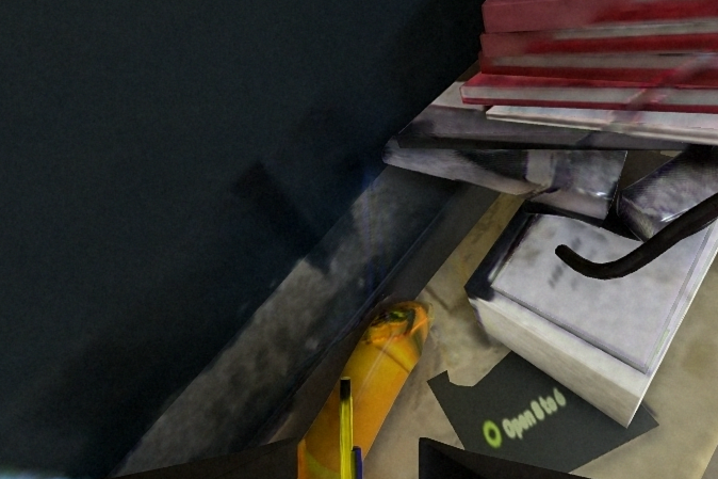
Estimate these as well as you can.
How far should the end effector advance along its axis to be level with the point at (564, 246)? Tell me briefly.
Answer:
Close to 3.0 cm.
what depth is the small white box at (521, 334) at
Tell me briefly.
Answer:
17.4 cm.
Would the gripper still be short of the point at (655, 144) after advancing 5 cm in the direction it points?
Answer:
No.
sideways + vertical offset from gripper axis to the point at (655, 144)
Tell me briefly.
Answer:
Move 10.4 cm right and 9.8 cm up.
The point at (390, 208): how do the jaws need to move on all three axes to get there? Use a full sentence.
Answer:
1.6 cm right, 7.9 cm up and 11.2 cm forward to get there.
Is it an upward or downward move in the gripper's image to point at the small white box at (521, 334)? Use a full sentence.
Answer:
It has to go up to point at the small white box at (521, 334).
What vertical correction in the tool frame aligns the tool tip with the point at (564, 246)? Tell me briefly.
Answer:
6.2 cm up relative to the gripper axis.
